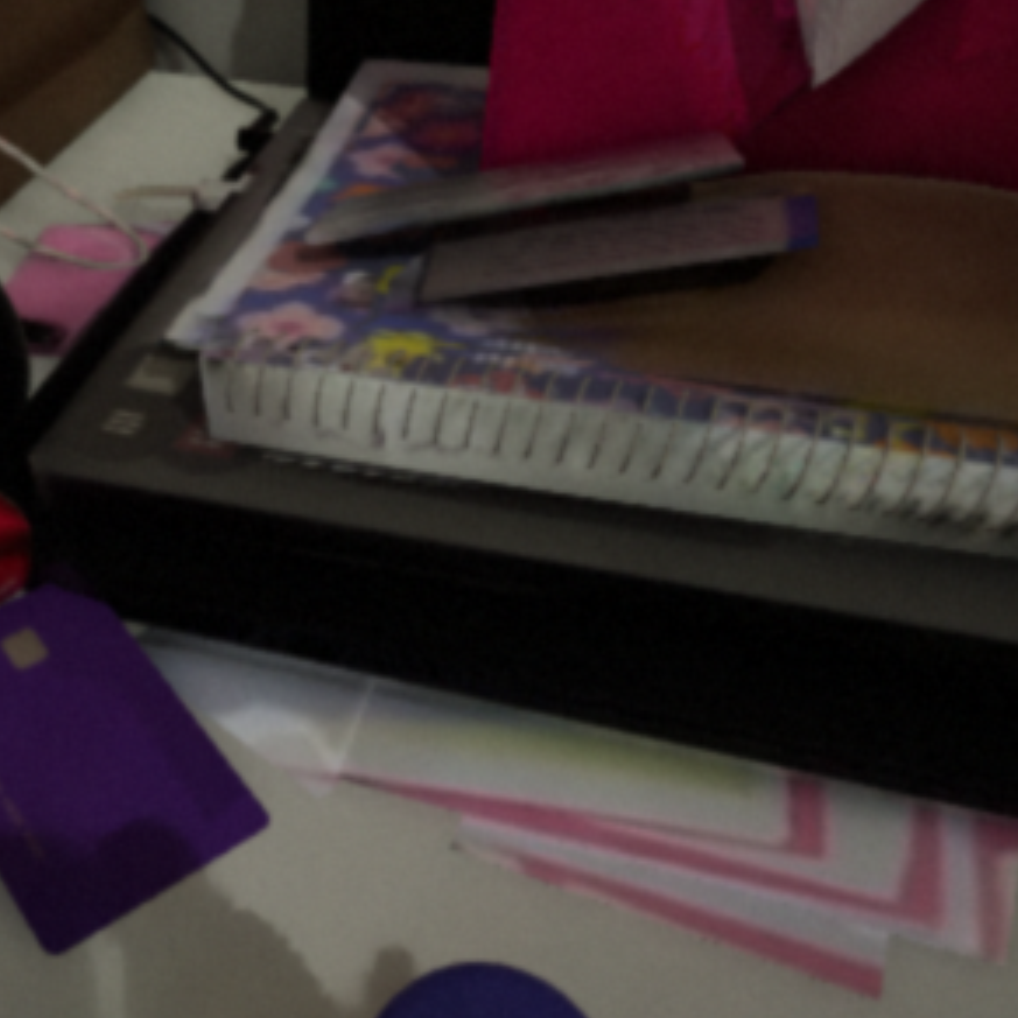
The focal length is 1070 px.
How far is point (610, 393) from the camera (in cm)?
25.2
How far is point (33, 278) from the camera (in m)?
0.376
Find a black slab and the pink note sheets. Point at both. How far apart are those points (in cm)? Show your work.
Black slab: at (655, 687), depth ~ 24.2 cm
Pink note sheets: at (701, 872), depth ~ 22.1 cm
Gap across the image ~ 3.7 cm
Depth gap = 24.2 - 22.1 = 2.1 cm
Distance = sqrt(gap across the image**2 + depth gap**2) = sqrt(3.7**2 + 2.1**2) = 4.3 cm
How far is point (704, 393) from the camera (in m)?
0.252
